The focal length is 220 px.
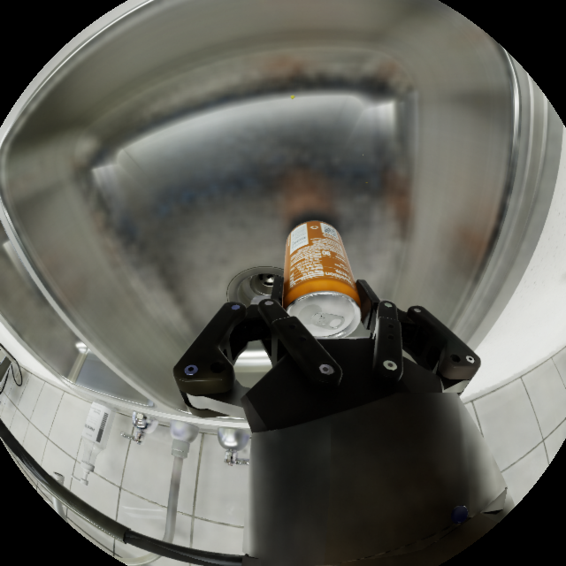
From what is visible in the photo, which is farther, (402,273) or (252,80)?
(402,273)

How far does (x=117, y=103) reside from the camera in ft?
0.350

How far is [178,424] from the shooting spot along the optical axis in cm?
31.0

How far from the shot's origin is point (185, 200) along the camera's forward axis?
20.6 centimetres

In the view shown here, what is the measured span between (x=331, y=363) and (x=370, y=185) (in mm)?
183

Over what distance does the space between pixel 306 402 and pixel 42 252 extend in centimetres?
24.6

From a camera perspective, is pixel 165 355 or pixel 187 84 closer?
pixel 187 84

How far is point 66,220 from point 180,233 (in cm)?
13.6

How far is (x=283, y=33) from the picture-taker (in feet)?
0.247

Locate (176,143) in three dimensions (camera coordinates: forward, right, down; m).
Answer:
(0.165, -0.101, -0.132)

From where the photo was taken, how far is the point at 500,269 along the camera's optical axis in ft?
0.328

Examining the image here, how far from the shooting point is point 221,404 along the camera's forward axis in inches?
2.86

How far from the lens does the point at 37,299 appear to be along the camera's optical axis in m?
0.288

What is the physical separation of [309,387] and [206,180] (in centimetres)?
20.1

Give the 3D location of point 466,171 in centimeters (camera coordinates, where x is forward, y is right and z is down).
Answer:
(9.8, 12.2, -7.4)

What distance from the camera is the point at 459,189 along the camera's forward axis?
0.111 m

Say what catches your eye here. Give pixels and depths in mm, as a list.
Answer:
- clear pump bottle [95,428]: 289 mm

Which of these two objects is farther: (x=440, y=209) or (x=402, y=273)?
(x=402, y=273)
